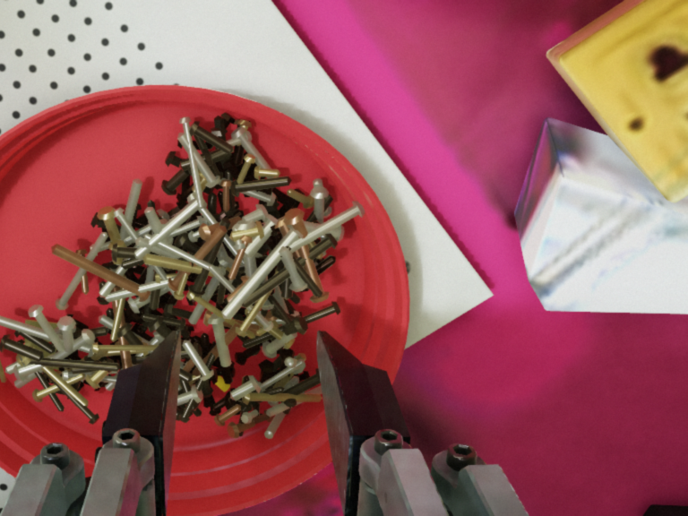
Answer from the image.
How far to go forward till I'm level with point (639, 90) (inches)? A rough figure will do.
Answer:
approx. 1 inch
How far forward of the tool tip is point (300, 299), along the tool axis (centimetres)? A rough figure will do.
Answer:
approx. 3 centimetres
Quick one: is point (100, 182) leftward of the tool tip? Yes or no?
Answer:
yes
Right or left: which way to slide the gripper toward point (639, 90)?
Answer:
right
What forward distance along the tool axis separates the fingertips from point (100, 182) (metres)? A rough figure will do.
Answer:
approx. 0.03 metres
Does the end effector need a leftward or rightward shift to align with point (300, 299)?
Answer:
right
